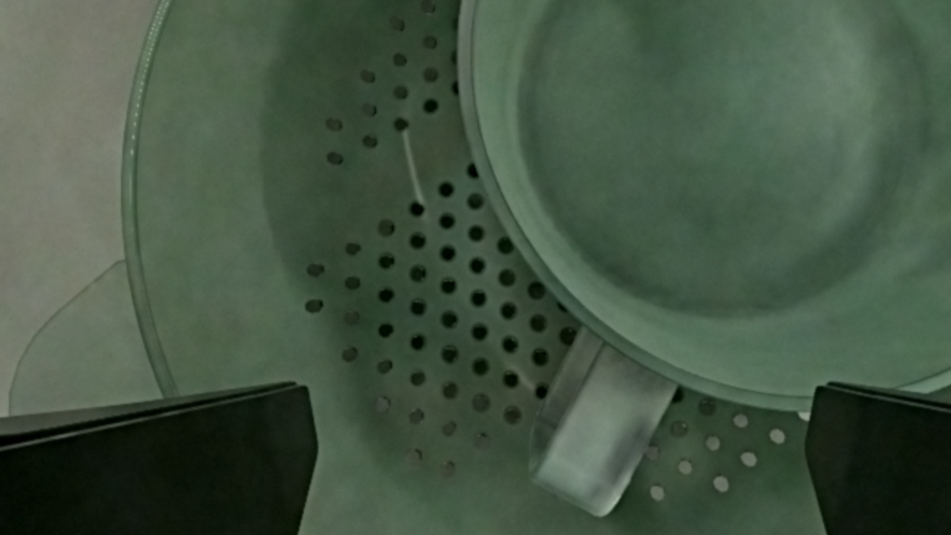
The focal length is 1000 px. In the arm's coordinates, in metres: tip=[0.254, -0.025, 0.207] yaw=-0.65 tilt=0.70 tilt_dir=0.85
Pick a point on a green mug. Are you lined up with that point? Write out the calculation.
Green mug: pixel (935, 58)
Spot straight below the gripper: (523, 344)
Offset right in the image ~ 0.103 m
Offset up in the image ~ 0.073 m
Image right, in the arm's axes = (cos(yaw), sin(yaw)) = (cos(-0.65), sin(-0.65)) = (0.796, -0.605)
Image up, in the arm's axes = (-sin(yaw), cos(yaw)) = (0.605, 0.796)
Move = offset right * image right + offset up * image up = 0.103 * (0.796, -0.605) + 0.073 * (0.605, 0.796) = (0.126, -0.004) m
New position = tip + move = (0.254, -0.025) + (0.126, -0.004) = (0.380, -0.029) m
Length of the move = sqrt(0.126**2 + (-0.004)**2) = 0.126 m
Lined up (within 0.02 m)? 0.126 >= 0.02, so no
